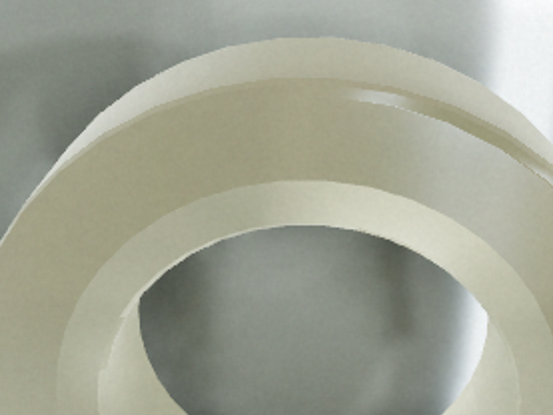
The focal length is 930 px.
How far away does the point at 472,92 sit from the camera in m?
0.061

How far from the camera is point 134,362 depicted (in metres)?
0.074

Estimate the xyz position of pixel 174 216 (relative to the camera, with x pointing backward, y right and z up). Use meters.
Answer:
(-0.058, -0.006, -0.001)

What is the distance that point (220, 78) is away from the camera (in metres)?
0.058

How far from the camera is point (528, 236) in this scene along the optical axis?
0.189 ft

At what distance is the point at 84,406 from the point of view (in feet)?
0.212

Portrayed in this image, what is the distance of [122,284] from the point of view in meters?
0.060

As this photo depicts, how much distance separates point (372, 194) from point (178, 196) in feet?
0.039

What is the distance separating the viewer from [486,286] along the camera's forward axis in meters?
0.059

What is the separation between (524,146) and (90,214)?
0.027 m

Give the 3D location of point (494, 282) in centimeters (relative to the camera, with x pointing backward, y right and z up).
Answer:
(-5.9, 1.4, -0.5)

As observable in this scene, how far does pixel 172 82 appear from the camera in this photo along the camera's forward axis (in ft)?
0.200

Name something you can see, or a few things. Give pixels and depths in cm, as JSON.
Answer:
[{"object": "tape roll", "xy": [538, 402], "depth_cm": 6.2}]

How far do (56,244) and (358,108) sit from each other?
0.021 m
